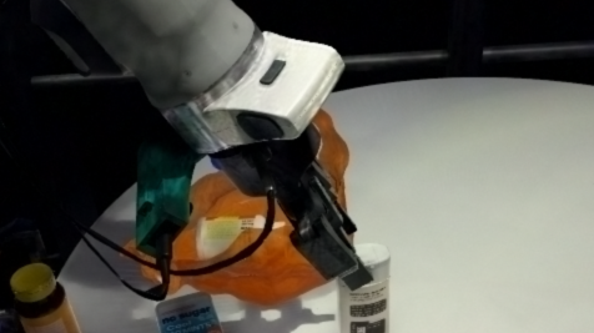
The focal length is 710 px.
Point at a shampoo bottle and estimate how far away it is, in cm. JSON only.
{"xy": [366, 312], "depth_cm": 62.8}
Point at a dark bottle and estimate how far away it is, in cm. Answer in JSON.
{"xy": [41, 324], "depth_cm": 67.4}
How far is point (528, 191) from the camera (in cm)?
82.8
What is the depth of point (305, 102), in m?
0.432
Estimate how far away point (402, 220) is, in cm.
82.2
